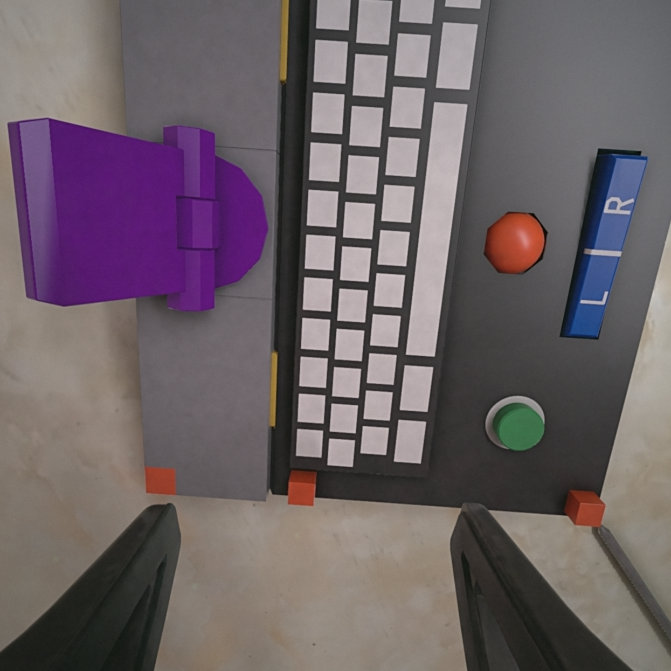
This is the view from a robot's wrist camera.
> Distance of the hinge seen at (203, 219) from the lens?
12.3 cm
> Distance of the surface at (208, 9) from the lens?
12.4 cm
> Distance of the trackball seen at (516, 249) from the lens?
13.9 cm
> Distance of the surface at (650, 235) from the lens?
14.2 cm
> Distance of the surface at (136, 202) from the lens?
10.8 cm
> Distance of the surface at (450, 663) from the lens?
24.3 cm
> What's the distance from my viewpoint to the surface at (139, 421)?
20.8 cm
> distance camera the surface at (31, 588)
23.6 cm
